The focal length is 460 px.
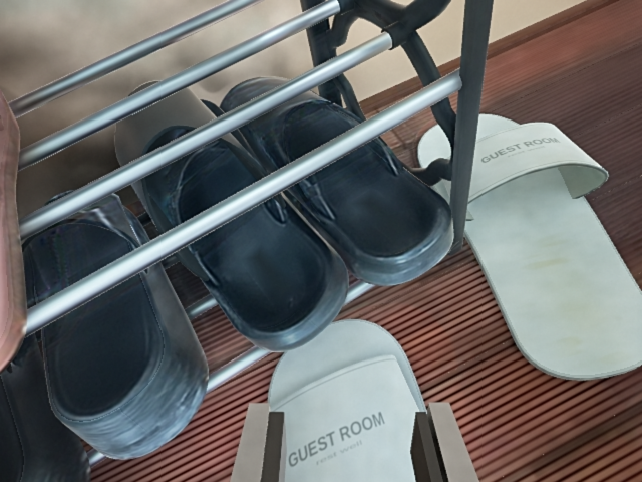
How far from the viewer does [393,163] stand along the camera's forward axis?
381mm

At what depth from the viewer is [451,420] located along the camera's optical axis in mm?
88

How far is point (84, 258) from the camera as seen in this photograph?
14.36 inches

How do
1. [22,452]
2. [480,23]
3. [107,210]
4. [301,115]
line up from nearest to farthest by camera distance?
[480,23]
[22,452]
[107,210]
[301,115]

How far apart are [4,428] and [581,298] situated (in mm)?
404

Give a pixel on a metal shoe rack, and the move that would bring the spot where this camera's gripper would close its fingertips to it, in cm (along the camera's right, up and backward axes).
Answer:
[398,25], offset (4.3, 17.2, -19.4)

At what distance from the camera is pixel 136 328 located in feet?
1.00

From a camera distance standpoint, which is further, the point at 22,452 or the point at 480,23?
the point at 22,452

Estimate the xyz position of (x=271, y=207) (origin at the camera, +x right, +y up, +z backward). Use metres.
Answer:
(-0.038, 0.026, -0.358)

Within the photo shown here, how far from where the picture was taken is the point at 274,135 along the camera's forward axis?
14.79 inches

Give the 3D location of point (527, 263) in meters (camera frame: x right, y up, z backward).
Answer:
(0.169, -0.018, -0.380)

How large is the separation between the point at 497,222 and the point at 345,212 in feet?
0.46

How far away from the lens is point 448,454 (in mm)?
82

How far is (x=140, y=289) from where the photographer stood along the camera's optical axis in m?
0.33

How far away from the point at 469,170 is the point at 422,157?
154 mm

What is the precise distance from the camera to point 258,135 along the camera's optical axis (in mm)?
393

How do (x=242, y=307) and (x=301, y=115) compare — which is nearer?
(x=242, y=307)

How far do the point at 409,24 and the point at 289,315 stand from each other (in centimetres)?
19.6
